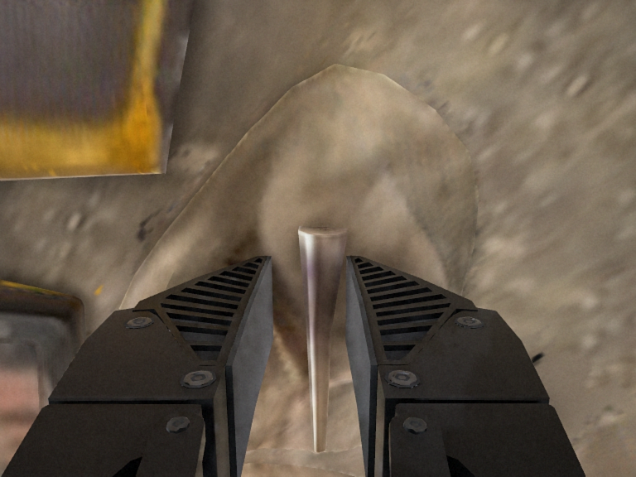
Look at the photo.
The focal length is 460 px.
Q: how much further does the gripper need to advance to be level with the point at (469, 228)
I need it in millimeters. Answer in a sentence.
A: In the gripper's forward direction, the gap from the tips to the point at (469, 228) measures 8 mm.
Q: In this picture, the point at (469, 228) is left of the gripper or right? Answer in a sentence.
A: To line up with the point at (469, 228), the gripper must shift right.
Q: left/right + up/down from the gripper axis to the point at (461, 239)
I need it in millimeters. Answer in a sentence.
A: To line the gripper up with the point at (461, 239) in its own frame, it should move 48 mm right and 17 mm up.
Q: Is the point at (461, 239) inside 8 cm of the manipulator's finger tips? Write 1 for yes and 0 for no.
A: 1
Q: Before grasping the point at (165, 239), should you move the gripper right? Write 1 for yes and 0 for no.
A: 0
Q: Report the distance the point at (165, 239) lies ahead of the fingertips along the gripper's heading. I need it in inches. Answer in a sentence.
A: To be level with the point at (165, 239), the gripper must still advance 0.4 in.
